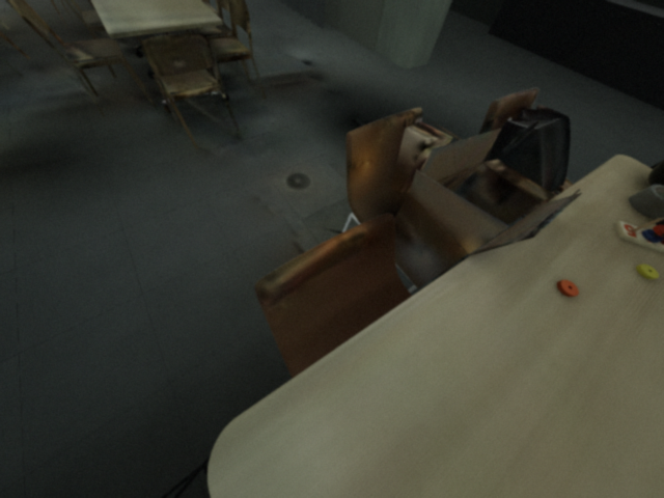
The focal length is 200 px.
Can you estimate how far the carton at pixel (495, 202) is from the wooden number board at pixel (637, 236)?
about 319 millimetres
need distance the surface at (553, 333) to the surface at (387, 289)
about 369 millimetres
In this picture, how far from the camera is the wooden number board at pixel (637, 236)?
about 529 millimetres
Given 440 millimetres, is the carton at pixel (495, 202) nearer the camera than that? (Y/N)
N
